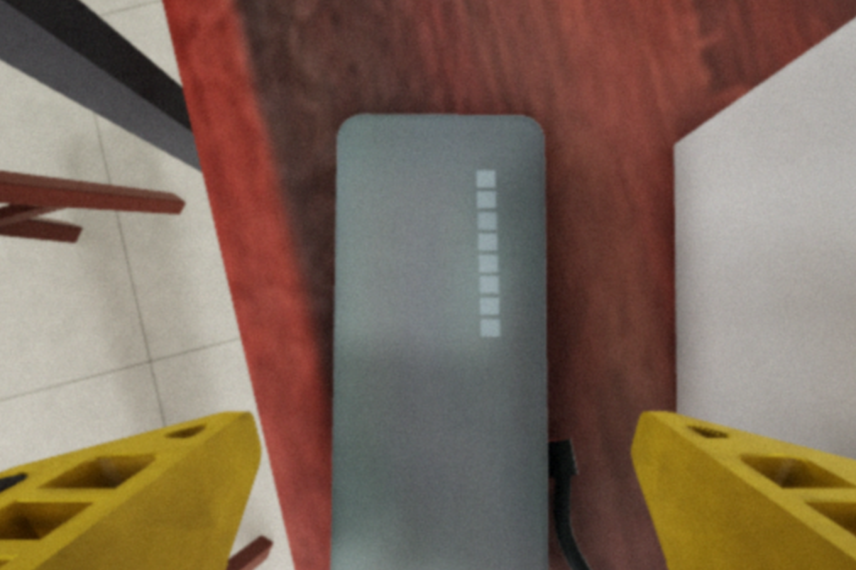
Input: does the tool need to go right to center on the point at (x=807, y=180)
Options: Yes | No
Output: Yes
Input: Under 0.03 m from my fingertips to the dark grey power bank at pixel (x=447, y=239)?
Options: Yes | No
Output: No
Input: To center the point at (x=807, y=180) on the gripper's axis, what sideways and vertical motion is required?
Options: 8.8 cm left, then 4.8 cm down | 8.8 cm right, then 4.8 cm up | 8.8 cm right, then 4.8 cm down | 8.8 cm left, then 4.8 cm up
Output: 8.8 cm right, then 4.8 cm up
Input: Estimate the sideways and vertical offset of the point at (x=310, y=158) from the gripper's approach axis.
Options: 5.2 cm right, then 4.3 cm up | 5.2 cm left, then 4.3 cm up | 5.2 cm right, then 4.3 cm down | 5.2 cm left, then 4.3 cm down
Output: 5.2 cm left, then 4.3 cm up
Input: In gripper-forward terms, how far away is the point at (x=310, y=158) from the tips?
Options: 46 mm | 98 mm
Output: 98 mm
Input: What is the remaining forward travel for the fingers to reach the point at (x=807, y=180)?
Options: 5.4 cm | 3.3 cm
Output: 3.3 cm
